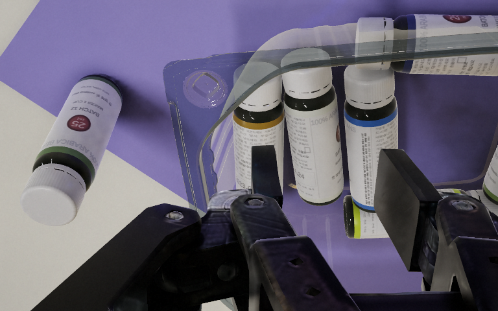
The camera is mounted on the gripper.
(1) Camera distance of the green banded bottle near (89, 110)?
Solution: 231 millimetres
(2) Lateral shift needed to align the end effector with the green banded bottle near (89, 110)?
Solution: left 91 millimetres
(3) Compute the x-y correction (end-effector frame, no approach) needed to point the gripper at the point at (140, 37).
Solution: left 71 millimetres, up 27 millimetres
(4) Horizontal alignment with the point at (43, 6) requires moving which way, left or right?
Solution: left
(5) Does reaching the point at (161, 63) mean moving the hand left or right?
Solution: left
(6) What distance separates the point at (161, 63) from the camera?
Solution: 250 millimetres
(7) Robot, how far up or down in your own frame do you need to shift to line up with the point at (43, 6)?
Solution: up 42 millimetres
